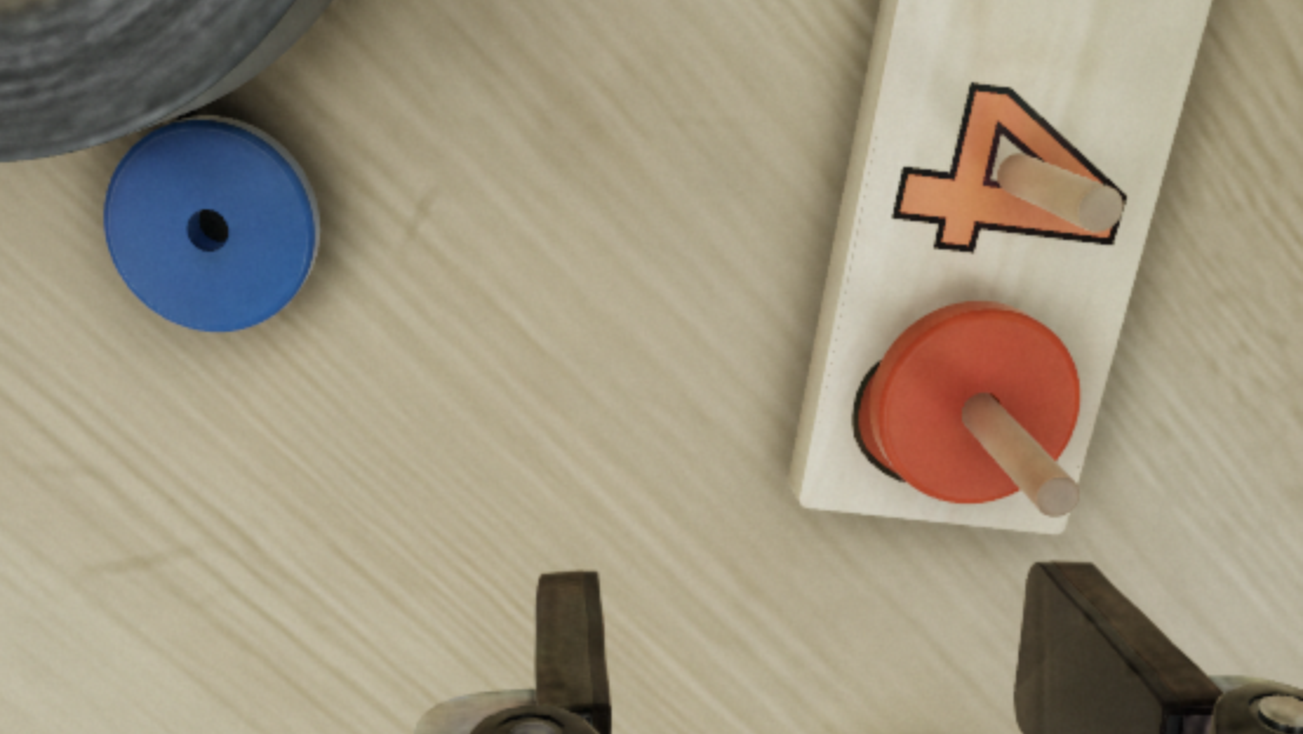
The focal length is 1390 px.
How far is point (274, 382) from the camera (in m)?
0.270
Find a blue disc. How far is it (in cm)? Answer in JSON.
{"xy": [238, 267], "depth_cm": 25.1}
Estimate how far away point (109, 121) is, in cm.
20.5
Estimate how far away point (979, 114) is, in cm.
24.2
